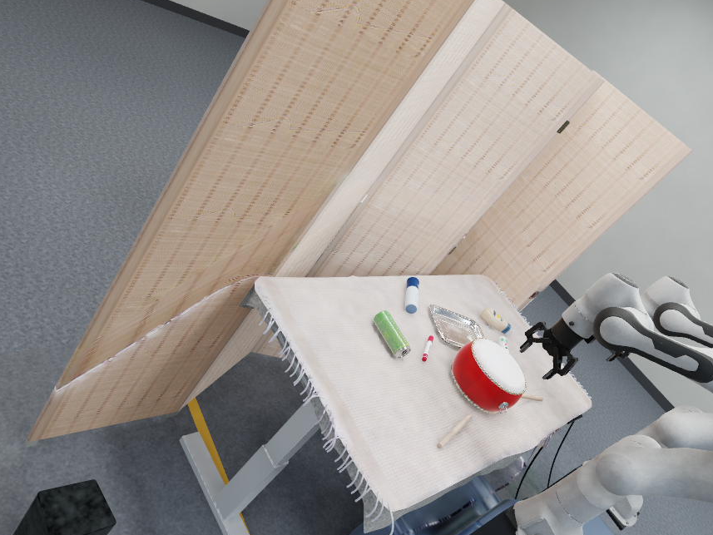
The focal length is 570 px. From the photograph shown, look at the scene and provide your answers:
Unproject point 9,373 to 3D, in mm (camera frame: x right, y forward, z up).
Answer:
(-1098, 1796, -335)

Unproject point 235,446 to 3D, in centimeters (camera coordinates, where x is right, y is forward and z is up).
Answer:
(-44.4, 210.8, -65.8)

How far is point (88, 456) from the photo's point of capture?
5.775ft

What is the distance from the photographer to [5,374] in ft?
5.859

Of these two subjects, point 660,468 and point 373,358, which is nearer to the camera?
point 660,468

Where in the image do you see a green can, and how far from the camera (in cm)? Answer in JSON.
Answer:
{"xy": [389, 329], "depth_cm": 176.2}

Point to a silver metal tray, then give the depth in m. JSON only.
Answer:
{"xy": [453, 329], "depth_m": 2.100}

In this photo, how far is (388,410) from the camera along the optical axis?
1.559 metres

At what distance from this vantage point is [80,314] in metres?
2.112

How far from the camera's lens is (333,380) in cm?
151.1

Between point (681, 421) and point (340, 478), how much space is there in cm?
123.9

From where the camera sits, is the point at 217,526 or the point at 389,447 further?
the point at 217,526

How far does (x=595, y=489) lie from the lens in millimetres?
1426

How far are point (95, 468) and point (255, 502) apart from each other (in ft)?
1.807

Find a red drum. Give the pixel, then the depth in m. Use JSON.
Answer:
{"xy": [495, 381], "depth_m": 1.755}

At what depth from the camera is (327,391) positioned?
1.468 meters

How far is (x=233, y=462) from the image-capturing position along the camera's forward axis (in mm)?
2054

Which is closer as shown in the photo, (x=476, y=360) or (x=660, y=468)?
(x=660, y=468)

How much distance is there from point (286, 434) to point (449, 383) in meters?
0.537

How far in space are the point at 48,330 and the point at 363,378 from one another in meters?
1.166
